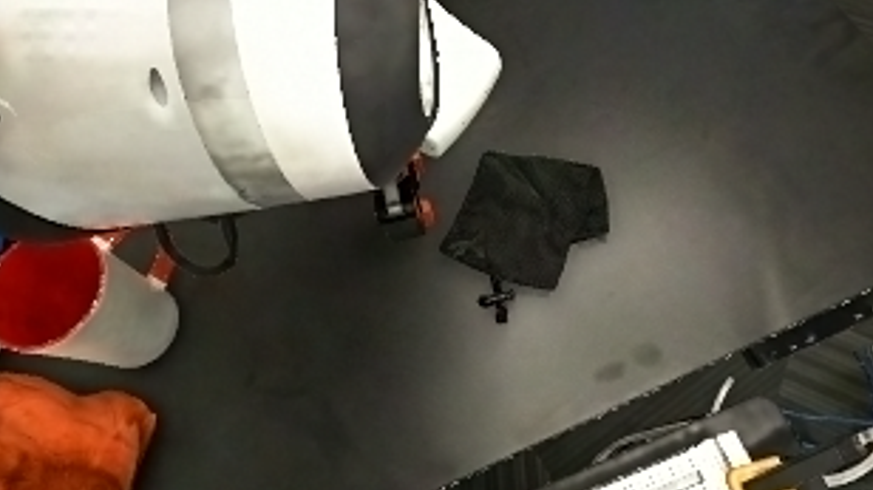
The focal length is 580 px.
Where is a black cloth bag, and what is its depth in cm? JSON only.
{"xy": [505, 233], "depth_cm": 48.2}
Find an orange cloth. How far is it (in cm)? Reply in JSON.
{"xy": [49, 474], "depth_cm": 45.0}
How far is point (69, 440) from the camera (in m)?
0.451
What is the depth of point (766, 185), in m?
0.494
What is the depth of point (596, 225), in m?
0.487
